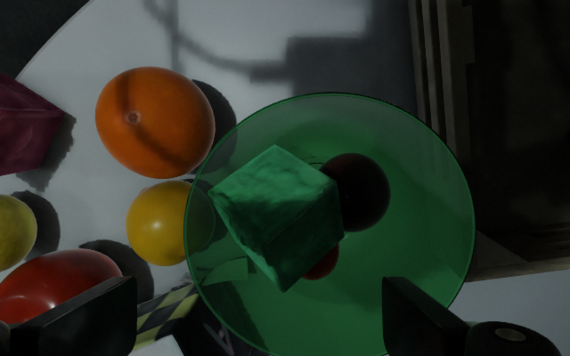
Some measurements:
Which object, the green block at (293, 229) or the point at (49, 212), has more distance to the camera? The point at (49, 212).
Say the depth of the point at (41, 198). 25.1cm.
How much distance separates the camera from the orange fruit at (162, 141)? 17.2cm.
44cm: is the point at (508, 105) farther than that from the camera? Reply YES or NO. NO.
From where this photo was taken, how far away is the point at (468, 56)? 17.0cm.
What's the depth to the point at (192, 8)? 21.9cm.
